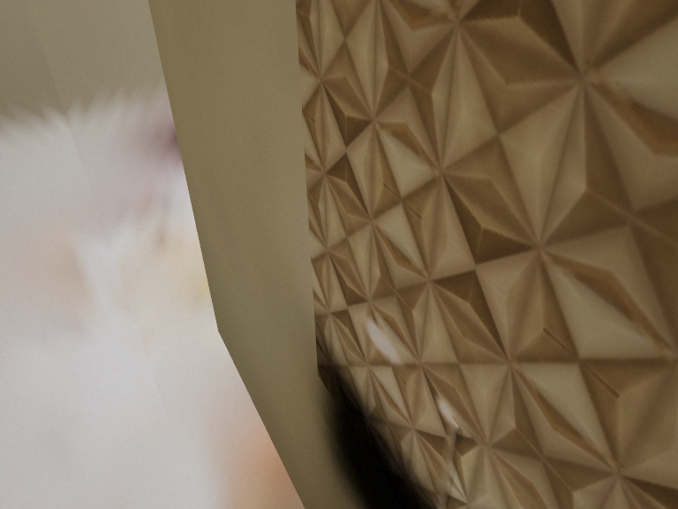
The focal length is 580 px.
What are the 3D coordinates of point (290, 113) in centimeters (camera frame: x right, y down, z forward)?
(-5.5, -16.1, 65.9)

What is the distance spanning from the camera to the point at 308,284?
2.626 feet

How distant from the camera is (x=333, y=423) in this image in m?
0.910

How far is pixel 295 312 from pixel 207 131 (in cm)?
41.5

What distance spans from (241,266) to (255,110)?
47.8cm

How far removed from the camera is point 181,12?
99.0cm

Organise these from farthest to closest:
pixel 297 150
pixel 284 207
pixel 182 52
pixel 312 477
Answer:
pixel 312 477, pixel 182 52, pixel 284 207, pixel 297 150

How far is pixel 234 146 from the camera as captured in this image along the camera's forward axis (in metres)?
0.940

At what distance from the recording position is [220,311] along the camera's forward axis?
1679 millimetres

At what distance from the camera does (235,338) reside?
5.158 feet

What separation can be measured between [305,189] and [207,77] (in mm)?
394

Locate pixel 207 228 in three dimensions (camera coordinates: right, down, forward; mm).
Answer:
(-330, -65, 1440)

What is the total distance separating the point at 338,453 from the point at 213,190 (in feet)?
1.967

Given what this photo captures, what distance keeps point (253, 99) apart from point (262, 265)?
1.103 feet

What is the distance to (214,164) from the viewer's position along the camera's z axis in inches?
44.15

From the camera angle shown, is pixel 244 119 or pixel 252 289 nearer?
pixel 244 119

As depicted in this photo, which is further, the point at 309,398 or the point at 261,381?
the point at 261,381

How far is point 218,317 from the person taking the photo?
1756 mm

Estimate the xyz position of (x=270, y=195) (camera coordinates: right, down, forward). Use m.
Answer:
(-0.100, -0.085, 0.837)

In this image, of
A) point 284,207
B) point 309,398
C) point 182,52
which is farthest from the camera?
point 182,52

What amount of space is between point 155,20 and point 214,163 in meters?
0.364

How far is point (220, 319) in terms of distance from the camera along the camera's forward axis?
5.682 ft

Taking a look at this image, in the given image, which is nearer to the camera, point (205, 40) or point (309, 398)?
point (205, 40)
